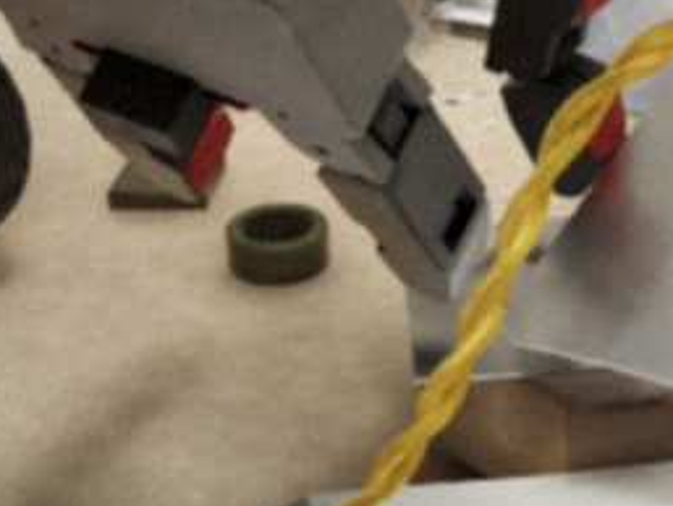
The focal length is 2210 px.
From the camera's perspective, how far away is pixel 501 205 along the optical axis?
46.88 inches

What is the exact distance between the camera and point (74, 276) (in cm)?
114.5

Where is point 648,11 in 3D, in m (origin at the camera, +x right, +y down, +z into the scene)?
(0.183, -0.142, 1.308)

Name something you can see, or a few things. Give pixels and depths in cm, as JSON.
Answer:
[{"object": "ring", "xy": [289, 258], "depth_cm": 111.4}]

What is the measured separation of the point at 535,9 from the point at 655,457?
193 millimetres

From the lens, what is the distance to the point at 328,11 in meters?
0.703

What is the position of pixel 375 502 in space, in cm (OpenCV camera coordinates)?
(0.8, 5.3, 47.0)

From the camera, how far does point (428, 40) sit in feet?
4.597

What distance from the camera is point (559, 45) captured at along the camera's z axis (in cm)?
94.8

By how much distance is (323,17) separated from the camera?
701 millimetres

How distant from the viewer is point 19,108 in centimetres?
110.2

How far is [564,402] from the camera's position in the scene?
89.5 cm
